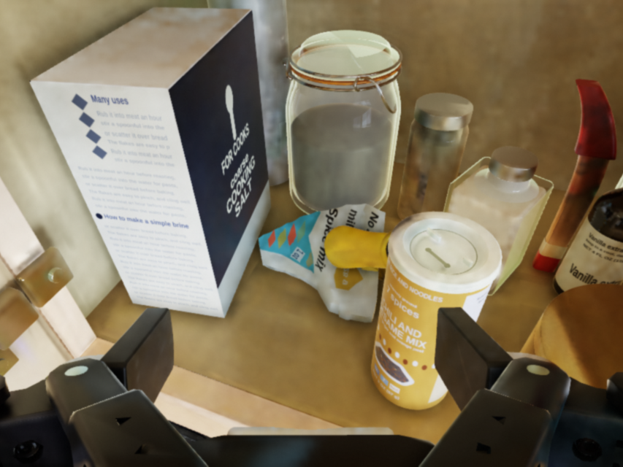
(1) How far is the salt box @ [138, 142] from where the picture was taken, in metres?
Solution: approx. 0.21 metres
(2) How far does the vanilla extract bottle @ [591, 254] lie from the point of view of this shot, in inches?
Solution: approx. 11 inches
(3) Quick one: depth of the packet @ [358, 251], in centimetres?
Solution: approx. 30 centimetres
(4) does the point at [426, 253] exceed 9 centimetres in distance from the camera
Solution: yes
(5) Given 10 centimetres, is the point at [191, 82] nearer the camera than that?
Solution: no
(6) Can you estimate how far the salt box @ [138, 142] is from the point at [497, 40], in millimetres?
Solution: approx. 289 millimetres
